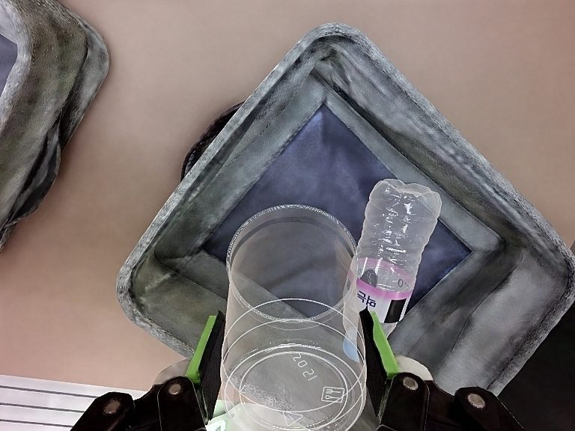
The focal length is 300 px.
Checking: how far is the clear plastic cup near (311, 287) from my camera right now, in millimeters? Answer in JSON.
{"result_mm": 131}
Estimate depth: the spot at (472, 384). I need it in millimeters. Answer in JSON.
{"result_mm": 248}
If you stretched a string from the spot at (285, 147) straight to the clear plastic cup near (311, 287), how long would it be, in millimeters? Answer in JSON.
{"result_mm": 143}
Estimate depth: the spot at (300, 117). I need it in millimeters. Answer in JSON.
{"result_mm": 234}
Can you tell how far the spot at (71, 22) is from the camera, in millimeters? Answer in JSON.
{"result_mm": 188}
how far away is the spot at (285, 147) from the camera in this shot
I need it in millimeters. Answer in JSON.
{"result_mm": 244}
